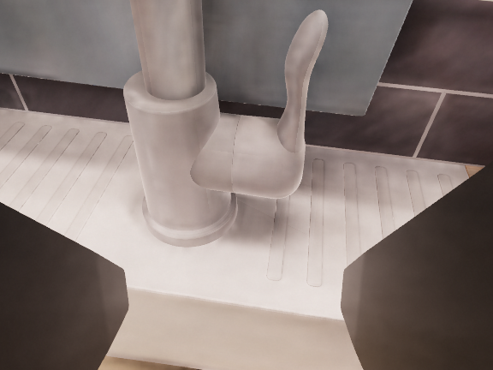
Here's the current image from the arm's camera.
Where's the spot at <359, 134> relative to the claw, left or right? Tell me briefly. Right.
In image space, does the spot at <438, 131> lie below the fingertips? No.
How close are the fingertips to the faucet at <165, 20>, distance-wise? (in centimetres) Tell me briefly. Something like 8.6 cm.
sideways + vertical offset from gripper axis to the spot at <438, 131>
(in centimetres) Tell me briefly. Move 11.3 cm to the right and 1.3 cm up.
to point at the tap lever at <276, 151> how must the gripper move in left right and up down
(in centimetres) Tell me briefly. Adjust 1.4 cm to the right and 1.9 cm up.
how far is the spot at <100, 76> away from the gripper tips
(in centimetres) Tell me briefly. I estimate 14.2 cm.
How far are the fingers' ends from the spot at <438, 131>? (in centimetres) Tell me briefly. 17.8 cm.
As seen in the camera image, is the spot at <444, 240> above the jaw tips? Yes.
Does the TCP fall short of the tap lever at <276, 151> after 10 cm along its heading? No
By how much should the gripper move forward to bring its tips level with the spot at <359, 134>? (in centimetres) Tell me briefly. Something like 14.6 cm.
